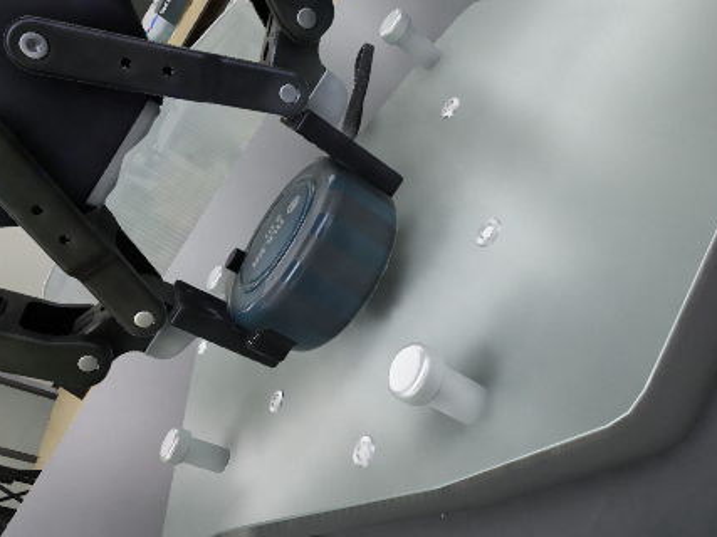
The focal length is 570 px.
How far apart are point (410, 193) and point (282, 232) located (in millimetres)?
53

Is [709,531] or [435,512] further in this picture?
[435,512]

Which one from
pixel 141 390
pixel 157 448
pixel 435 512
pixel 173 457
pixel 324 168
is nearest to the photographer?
pixel 435 512

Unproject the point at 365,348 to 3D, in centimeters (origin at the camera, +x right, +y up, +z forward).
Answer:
(0.2, -2.5, 18.0)

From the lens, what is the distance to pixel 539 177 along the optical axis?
0.487 ft

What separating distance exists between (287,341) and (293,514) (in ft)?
0.170

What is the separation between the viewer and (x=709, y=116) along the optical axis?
0.114 meters

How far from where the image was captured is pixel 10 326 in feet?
0.506

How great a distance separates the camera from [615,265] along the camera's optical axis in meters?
0.117

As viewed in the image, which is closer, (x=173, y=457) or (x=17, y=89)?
(x=17, y=89)

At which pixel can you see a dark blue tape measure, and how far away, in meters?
(324, 208), 0.157 meters

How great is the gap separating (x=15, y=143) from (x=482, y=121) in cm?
12.9

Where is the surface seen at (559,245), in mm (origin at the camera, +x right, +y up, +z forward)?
(47, 5, 132)

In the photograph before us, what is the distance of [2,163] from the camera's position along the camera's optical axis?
0.437 ft

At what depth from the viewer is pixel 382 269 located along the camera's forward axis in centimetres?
16.3

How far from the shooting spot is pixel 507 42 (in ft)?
0.632

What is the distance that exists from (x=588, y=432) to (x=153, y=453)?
1.022ft

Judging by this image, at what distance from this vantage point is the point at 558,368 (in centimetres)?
11.7
